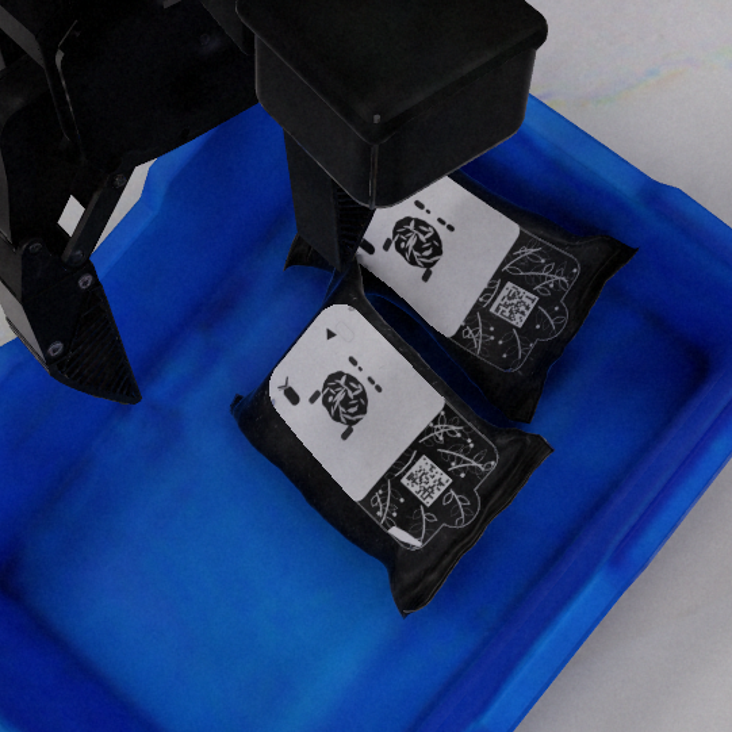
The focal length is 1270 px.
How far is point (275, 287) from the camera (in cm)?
55.7
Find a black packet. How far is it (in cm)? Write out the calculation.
Pixel: (357, 472)
Edge pixels: (286, 349), (481, 536)
Apparent size = √((481 - 286)² + (536 - 349)²) = 270 px
Actual size ≈ 10.8 cm
Depth = focal length · actual size / apparent size = 1270 · 10.8 / 270 = 50.8 cm
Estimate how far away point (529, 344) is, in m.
0.51
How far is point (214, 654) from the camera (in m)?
0.53
